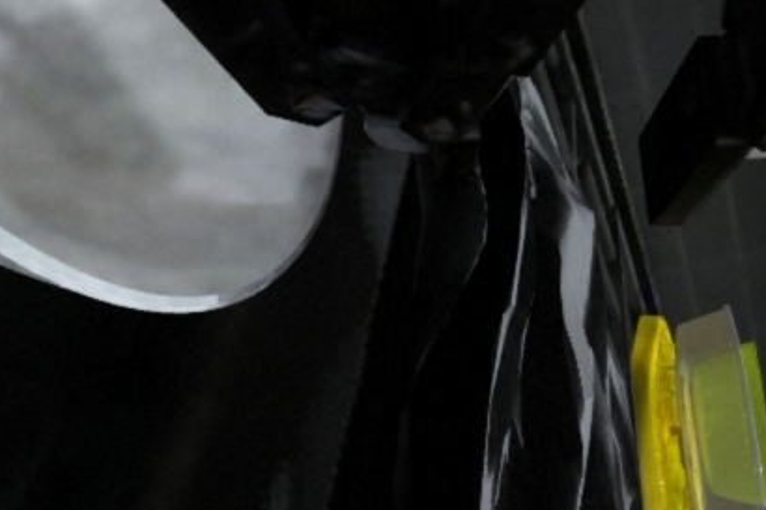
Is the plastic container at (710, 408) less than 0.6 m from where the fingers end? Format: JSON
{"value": true}
